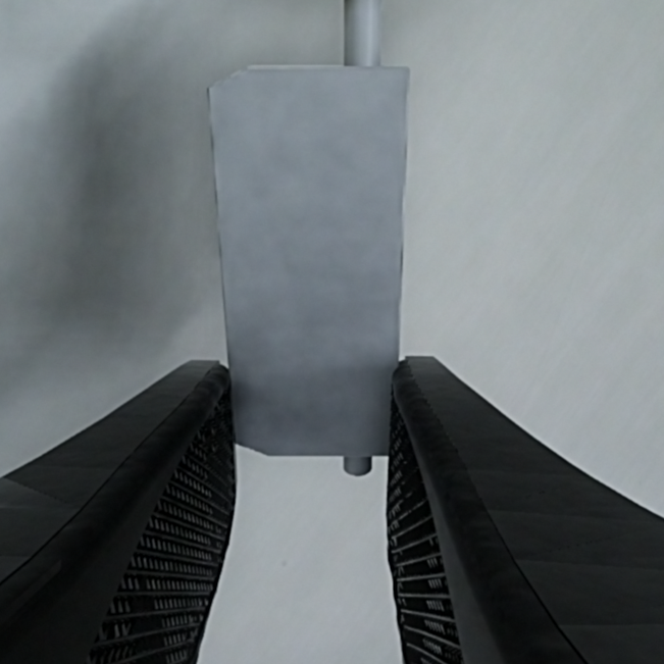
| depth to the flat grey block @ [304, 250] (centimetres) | 7.7 |
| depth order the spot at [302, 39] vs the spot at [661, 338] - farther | spot at [661, 338] |
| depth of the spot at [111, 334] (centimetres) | 11.3 |
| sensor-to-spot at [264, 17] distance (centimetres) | 10.8 |
